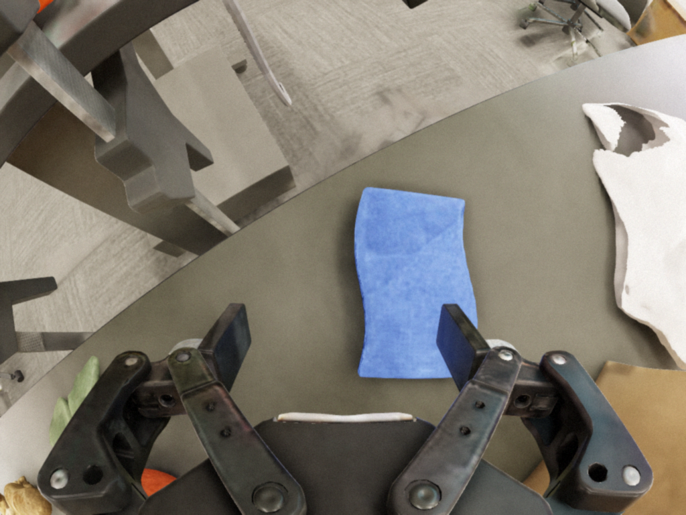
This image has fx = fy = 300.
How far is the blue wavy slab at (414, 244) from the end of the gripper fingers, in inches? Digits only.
2

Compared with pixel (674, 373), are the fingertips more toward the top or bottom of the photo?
top

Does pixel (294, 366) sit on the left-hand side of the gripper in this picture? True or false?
true

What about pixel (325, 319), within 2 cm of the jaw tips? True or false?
false

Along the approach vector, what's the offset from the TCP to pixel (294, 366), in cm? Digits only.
2

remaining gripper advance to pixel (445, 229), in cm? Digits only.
4

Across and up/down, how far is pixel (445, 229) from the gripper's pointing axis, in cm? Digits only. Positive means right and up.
+6, +3

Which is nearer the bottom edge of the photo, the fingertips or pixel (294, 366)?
pixel (294, 366)

